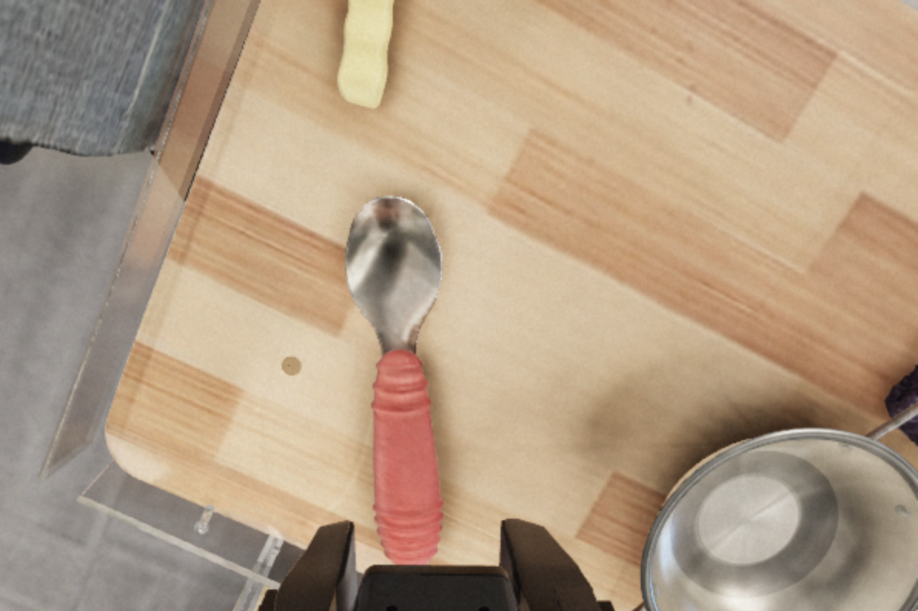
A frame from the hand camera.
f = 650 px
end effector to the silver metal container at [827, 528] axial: 0.05 m.
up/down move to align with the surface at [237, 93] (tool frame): Up: 0.13 m.
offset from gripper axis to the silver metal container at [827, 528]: Right: 0.15 m / down: 0.02 m.
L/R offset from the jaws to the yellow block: Left: 0.02 m.
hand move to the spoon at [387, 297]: Left: 0.01 m / up: 0.07 m / forward: 0.05 m.
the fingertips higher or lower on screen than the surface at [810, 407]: Lower.
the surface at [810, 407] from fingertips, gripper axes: Right: 0.14 m / up: 0.03 m / forward: 0.05 m.
